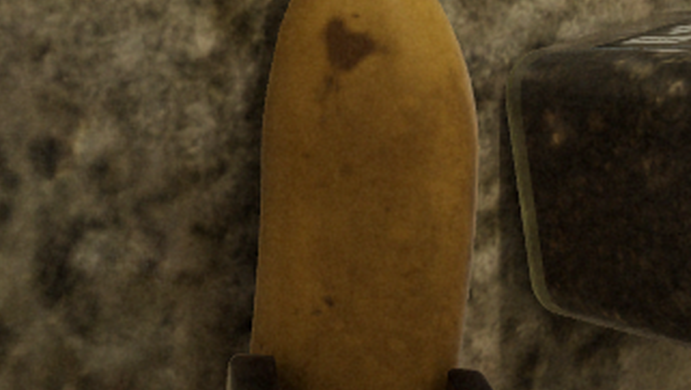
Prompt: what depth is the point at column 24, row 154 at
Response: 158mm.

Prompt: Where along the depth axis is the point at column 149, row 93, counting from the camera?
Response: 170mm.

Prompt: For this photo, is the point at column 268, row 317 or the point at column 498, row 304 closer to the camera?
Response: The point at column 268, row 317.

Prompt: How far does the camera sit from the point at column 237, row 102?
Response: 181mm.

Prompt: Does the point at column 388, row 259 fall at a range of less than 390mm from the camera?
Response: Yep.

